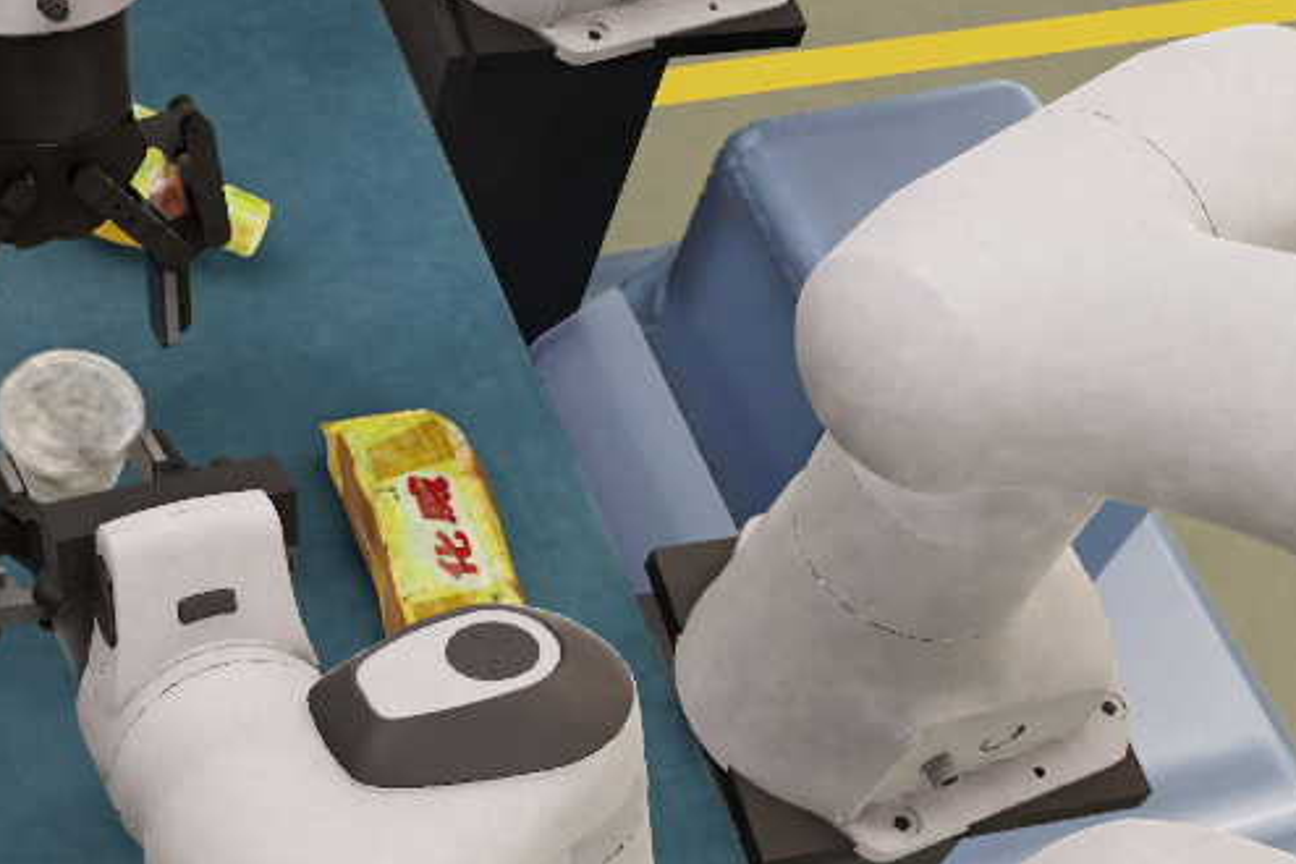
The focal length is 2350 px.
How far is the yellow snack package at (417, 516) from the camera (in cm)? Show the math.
Physical size ≈ 6.9 cm
Edge pixels: (356, 537), (492, 493)
Size in pixels = √((492 − 356)² + (537 − 493)²) = 143 px
Depth = focal length × physical size / size in pixels = 2350 × 6.9 / 143 = 113.4 cm
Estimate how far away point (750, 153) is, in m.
1.30
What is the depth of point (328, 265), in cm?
124.5
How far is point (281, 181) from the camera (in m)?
1.27
